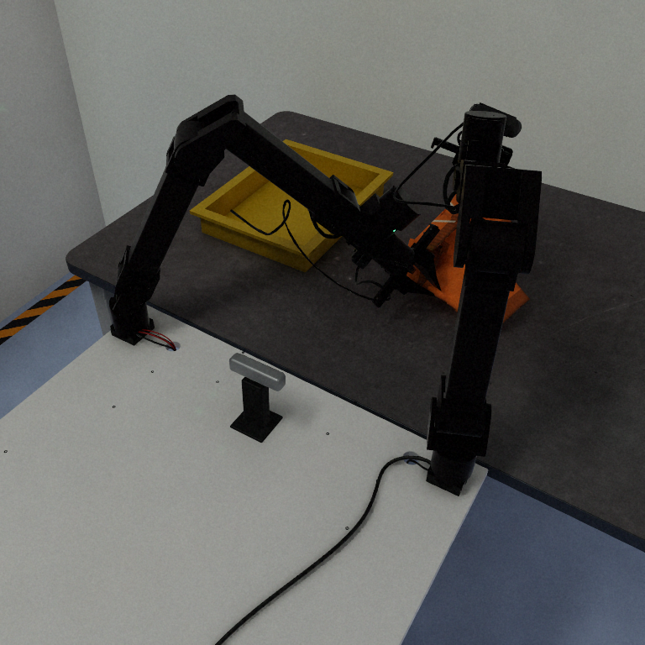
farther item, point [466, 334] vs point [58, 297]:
Point [58, 297]
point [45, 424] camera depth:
109.9 cm
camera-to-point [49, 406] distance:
112.8 cm
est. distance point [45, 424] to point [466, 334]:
65.9 cm
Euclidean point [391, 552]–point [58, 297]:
189.0 cm
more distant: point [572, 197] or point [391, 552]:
Point [572, 197]
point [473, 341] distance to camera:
87.9 cm
